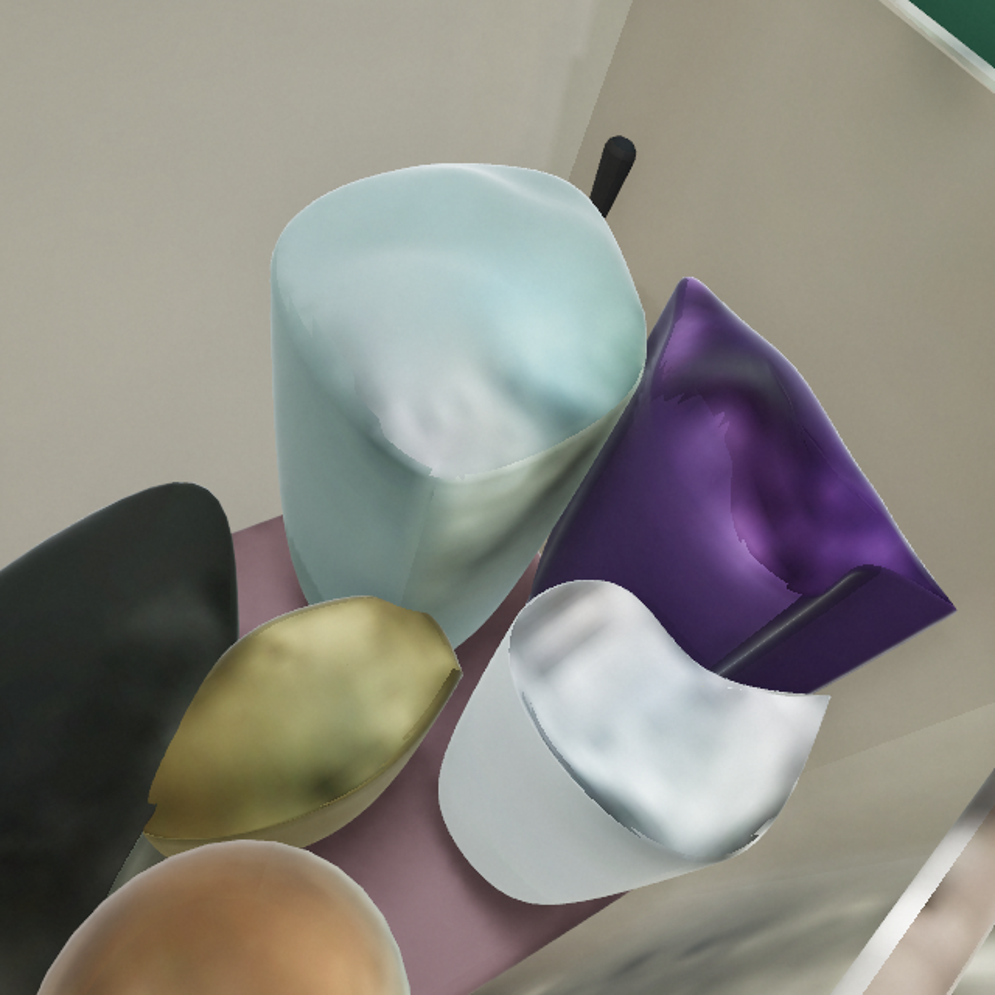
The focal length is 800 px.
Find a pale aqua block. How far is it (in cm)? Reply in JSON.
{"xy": [395, 359], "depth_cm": 12.4}
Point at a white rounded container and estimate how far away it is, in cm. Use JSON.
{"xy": [588, 694], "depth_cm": 12.7}
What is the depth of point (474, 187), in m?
0.146
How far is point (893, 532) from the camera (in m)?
0.127
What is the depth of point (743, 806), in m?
0.119
